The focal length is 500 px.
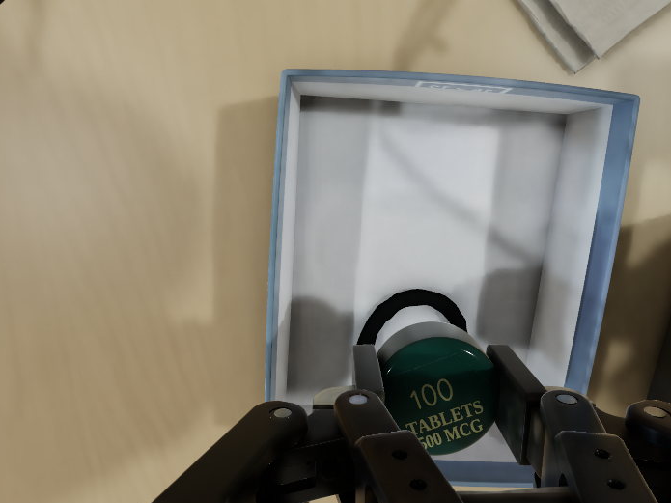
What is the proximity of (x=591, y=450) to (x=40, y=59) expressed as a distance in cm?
25.5

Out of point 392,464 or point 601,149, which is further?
point 601,149

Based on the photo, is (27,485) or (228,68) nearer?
(228,68)

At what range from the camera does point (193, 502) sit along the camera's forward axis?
3.36 inches

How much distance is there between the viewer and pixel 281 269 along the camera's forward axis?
203 mm

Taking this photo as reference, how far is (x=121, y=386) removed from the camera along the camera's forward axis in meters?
0.26

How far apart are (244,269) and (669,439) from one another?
0.18 m

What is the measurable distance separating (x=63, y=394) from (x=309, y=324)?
13.3cm

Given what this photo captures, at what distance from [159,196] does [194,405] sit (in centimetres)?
10.8

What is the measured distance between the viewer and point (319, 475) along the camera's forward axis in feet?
0.38

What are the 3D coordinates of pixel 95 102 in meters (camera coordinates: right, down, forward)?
(-0.108, -0.067, 0.229)

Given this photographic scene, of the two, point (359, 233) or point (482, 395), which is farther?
point (359, 233)

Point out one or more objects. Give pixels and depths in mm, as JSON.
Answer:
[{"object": "black ring", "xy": [449, 306], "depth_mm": 233}]

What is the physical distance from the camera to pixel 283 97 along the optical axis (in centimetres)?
17.3

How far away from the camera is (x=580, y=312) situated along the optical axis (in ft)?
0.65

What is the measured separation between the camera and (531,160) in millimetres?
229

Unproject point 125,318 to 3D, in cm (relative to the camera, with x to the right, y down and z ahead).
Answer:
(-10.4, 3.3, 24.8)

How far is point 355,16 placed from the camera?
0.22 m
